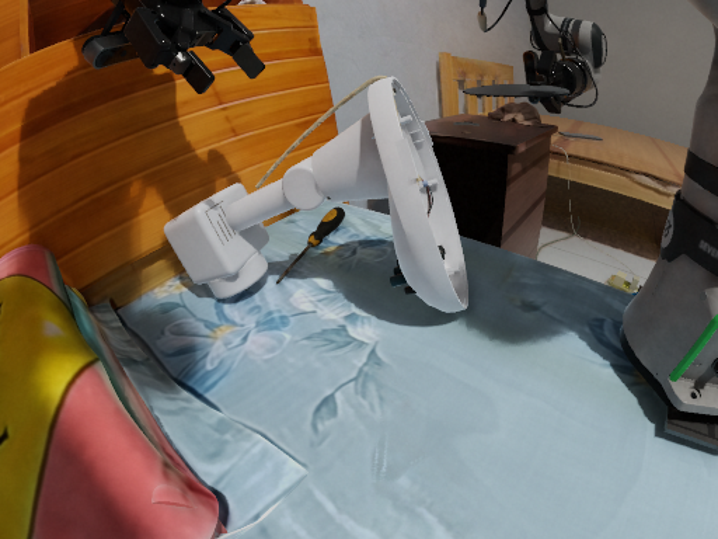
Along the camera's viewing axis, the crumpled cloth seen at (516,110) is 77.8 centimetres out.
Looking through the camera, the spot at (55,451) is about 10.7 centimetres away.
The depth of the spot at (121,42) exceeds that of the spot at (125,404) by 4.6 centimetres.
Of the pair the spot at (53,476) and the spot at (686,247), the one farther out is the spot at (686,247).
